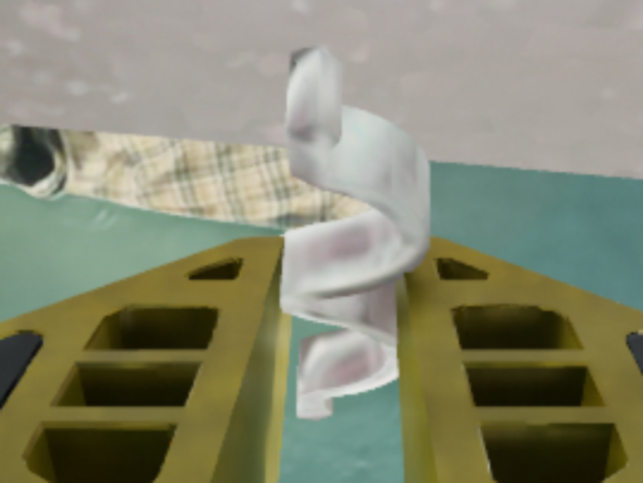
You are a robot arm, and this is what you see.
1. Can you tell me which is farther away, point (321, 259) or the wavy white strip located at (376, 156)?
point (321, 259)
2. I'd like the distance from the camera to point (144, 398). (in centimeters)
about 12.3 centimeters
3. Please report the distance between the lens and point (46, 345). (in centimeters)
about 12.4 centimeters
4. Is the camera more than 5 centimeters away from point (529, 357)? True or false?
true
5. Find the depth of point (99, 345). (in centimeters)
about 12.8 centimeters
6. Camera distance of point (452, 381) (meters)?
about 0.116 meters
